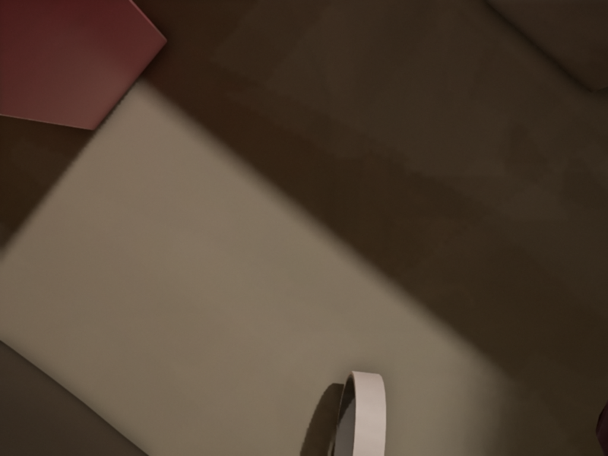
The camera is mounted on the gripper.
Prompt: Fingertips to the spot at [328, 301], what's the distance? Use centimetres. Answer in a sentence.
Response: I estimate 22.0 centimeters.

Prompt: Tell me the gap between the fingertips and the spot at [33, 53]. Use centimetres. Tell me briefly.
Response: Close to 13.5 centimeters.

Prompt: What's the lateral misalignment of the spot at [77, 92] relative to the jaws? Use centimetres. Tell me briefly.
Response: Should be 7.9 centimeters left.

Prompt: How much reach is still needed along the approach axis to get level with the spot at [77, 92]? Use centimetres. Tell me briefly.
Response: Roughly 16.1 centimeters.

